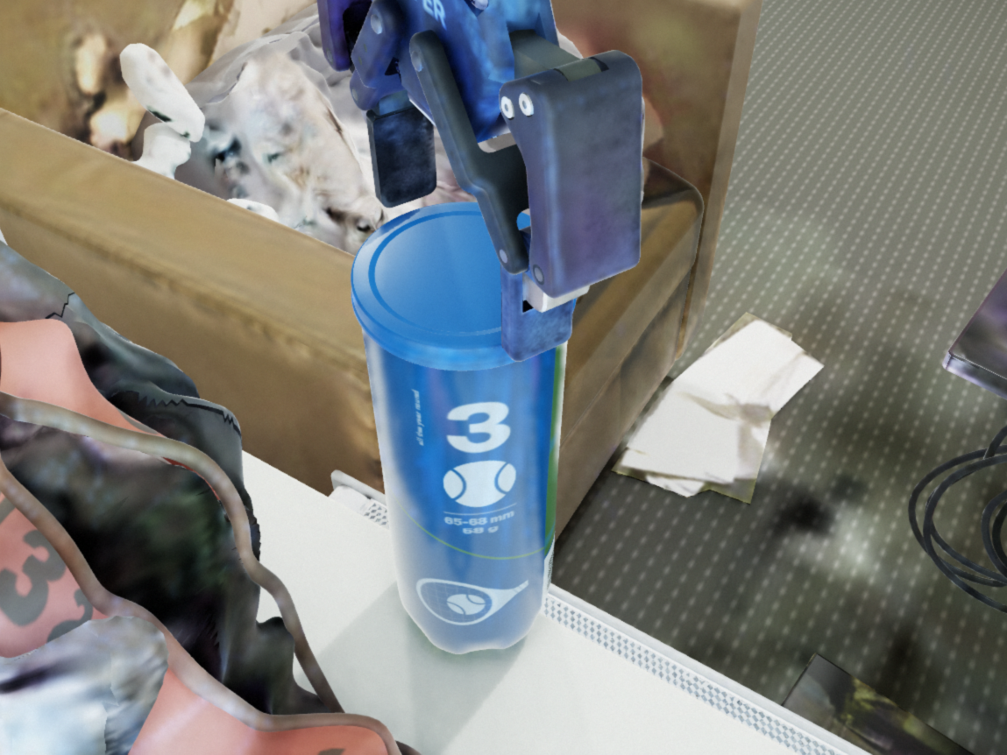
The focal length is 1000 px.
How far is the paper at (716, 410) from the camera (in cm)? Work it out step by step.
Actual span: about 18.1 cm
Opposite edges: (668, 385), (766, 437)
Span in the image = sqrt((766 - 668)^2 + (437 - 385)^2) = 111 px
Depth = focal length * actual span / span in the image = 1000 * 18.1 / 111 = 163.1 cm
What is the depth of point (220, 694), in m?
0.331
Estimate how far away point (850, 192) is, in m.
2.061
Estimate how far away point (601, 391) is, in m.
1.242
